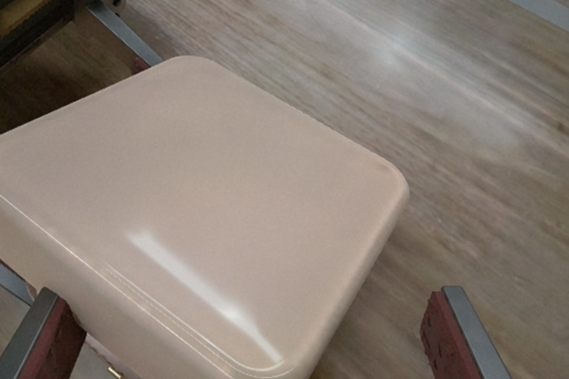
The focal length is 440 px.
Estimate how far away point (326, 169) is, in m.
0.13
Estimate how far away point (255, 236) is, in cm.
10.7
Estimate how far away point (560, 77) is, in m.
0.22
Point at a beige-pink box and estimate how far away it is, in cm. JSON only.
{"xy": [210, 182], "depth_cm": 11.7}
